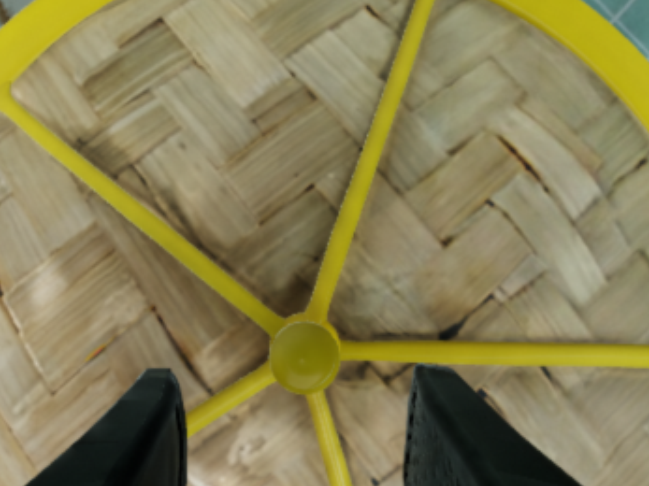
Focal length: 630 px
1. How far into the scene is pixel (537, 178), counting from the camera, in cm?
About 14.5 cm.
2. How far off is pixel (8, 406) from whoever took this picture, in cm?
Depth: 13.8 cm.
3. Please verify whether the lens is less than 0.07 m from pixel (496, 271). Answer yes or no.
No.
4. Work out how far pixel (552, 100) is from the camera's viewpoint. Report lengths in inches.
It's roughly 6.0 in from the lens.
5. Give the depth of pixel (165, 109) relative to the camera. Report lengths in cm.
It's roughly 14.4 cm from the lens.
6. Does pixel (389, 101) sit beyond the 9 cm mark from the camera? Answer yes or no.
Yes.
